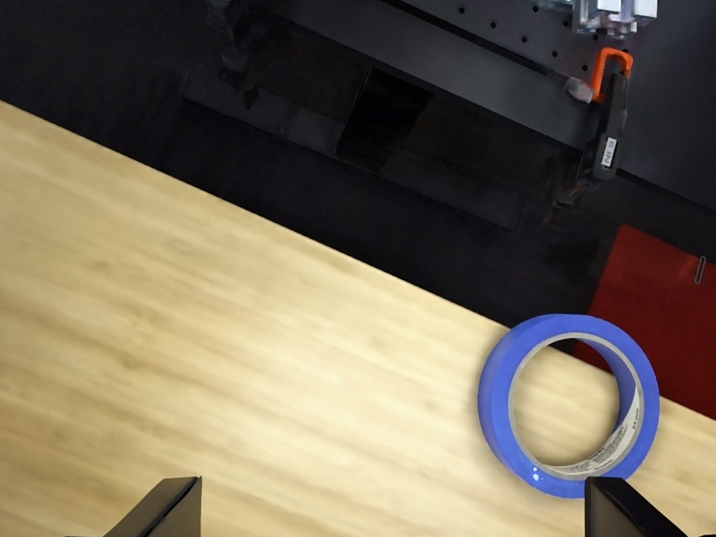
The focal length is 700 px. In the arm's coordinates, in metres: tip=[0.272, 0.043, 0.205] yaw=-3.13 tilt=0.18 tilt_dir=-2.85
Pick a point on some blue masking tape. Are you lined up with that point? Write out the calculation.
Blue masking tape: at (641, 418)
Going straight down, the gripper lands at: (313, 384)
Error right in the picture ≈ 0.186 m
Error up in the picture ≈ -0.020 m
Picture right, in the arm's axes = (cos(yaw), sin(yaw)) = (cos(-3.13), sin(-3.13)) = (-1.000, -0.012)
Picture up, in the arm's axes = (-sin(yaw), cos(yaw)) = (0.012, -1.000)
Move = error right × picture right + error up × picture up = 0.186 × (-1.000, -0.012) + (-0.020) × (0.012, -1.000) = (-0.186, 0.018) m
Goal = tip + move = (0.272, 0.043) + (-0.186, 0.018) = (0.086, 0.061) m
Length of the move = √((-0.186)² + 0.018²) = 0.187 m
Lined up (within 0.02 m)? 0.187 ≥ 0.02, so no
